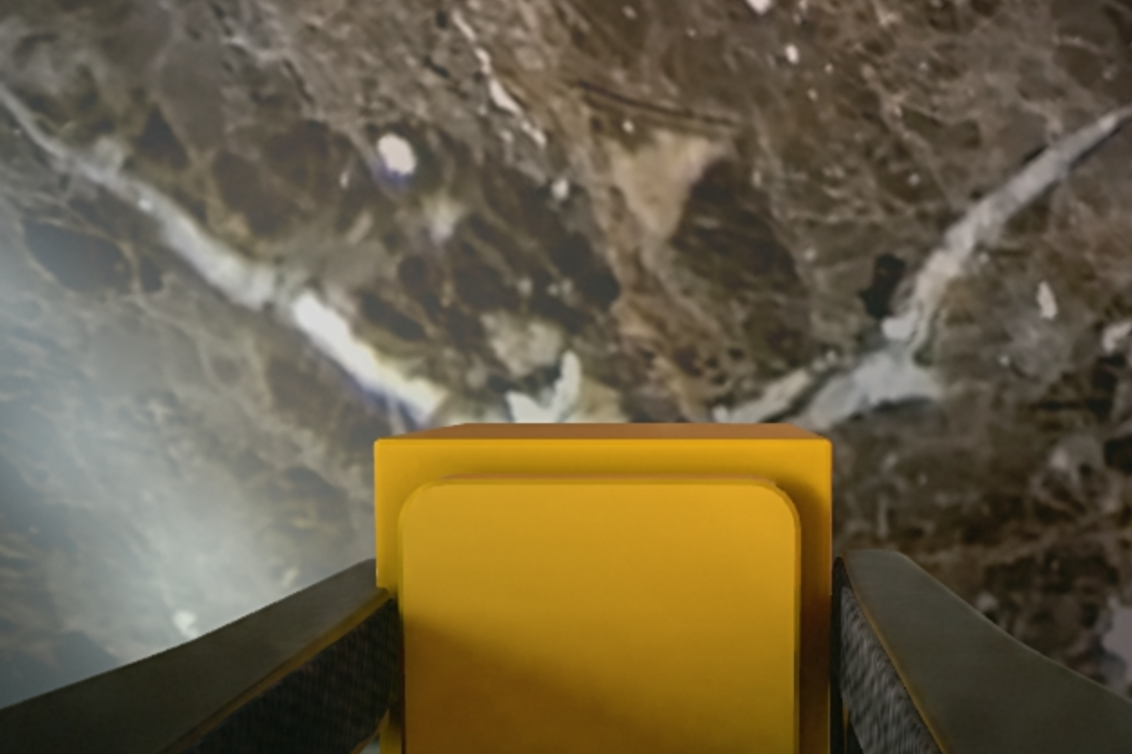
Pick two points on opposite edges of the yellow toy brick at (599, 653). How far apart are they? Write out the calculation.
Physical size ≈ 2.9 cm
Edge pixels: (397, 653), (829, 653)
Size in pixels = 829 - 397 = 432 px
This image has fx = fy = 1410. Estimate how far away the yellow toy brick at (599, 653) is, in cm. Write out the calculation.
Distance = focal length · physical size / size in pixels = 1410 · 2.9 / 432 = 9.5 cm
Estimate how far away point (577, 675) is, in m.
0.093
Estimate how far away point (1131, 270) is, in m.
0.191
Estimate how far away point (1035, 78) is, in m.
0.190
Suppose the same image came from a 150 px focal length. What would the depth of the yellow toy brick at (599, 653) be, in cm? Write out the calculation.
Distance = focal length · physical size / size in pixels = 150 · 2.9 / 432 = 1.0 cm
